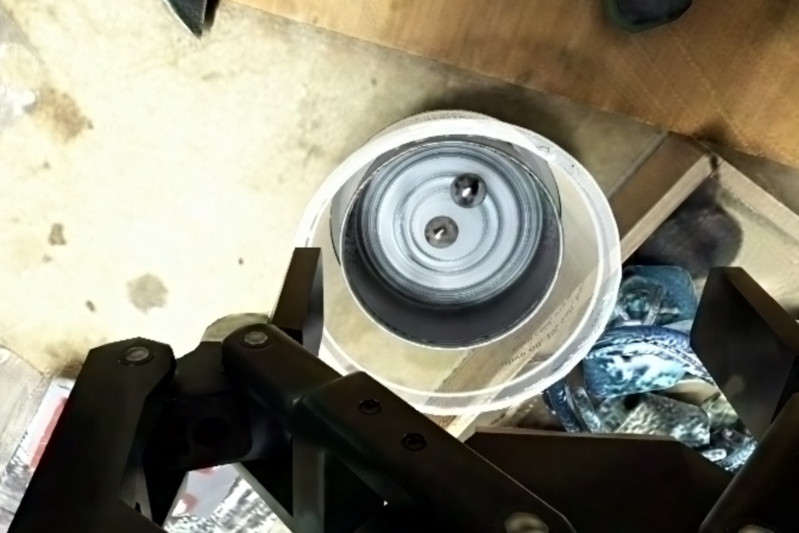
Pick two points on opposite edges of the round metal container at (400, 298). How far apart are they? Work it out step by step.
Actual span ≈ 8.8 cm
Edges: (338, 243), (564, 243)
Apparent span = 564 − 338 = 226 px
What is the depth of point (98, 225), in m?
0.31
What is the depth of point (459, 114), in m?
0.26
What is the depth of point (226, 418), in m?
0.12
